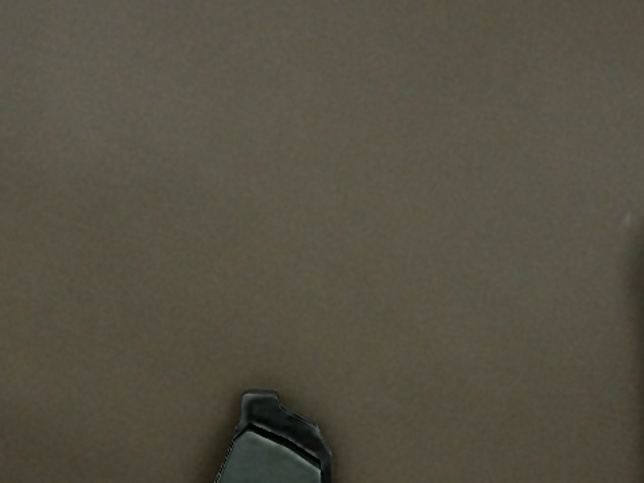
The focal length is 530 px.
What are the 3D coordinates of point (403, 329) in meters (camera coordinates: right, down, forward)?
(0.023, 0.025, 0.148)

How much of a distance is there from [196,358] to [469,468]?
3.62 inches

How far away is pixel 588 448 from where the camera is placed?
0.518ft

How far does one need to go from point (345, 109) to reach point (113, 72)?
0.067 metres

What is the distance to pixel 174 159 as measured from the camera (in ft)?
0.456

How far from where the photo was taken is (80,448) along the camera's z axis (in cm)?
14.1

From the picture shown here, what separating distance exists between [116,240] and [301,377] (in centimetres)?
6.4

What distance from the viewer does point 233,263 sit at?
0.142 m

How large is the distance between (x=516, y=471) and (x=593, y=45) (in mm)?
140

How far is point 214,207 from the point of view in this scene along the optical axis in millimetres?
141

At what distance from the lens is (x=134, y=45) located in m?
0.137

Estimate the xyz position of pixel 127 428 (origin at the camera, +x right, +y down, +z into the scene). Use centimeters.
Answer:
(-5.6, 5.6, 14.2)

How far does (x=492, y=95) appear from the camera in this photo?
0.148 meters

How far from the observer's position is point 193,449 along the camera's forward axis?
0.144 m

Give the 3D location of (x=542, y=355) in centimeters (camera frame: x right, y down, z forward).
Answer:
(6.9, 3.6, 15.4)

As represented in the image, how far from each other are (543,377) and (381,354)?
5.5 cm

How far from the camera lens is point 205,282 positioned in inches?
5.57

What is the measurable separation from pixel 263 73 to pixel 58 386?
0.110m
